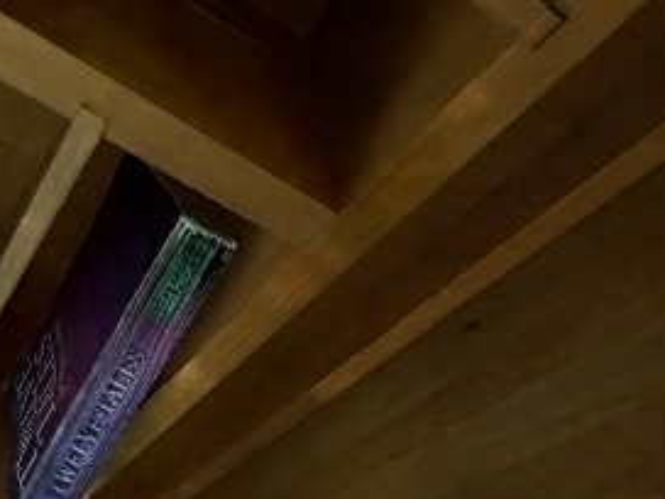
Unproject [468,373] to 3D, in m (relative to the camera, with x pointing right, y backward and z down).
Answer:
(0.066, -0.340, 0.067)

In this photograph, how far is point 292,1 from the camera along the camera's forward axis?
10.96 inches

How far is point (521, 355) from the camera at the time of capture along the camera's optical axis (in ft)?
1.054

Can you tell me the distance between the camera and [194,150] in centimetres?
16.3

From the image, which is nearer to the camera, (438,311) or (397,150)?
(397,150)

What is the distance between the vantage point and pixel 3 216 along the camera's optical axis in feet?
1.076

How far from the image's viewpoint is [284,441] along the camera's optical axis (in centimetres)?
43.2

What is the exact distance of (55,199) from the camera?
165 millimetres

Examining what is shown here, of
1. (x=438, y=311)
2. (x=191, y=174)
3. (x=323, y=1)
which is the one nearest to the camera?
(x=191, y=174)

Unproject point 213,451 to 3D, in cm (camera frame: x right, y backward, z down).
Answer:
(-10.0, -46.4, 16.7)

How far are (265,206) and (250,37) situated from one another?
0.315ft

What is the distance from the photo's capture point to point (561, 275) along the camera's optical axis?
32.8 cm

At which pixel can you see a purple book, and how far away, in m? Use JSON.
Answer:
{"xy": [177, 258], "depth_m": 0.216}

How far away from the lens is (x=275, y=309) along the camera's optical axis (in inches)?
8.23

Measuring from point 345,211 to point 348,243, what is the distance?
0.042ft

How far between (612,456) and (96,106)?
0.789 ft

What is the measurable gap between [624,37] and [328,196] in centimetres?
20.0
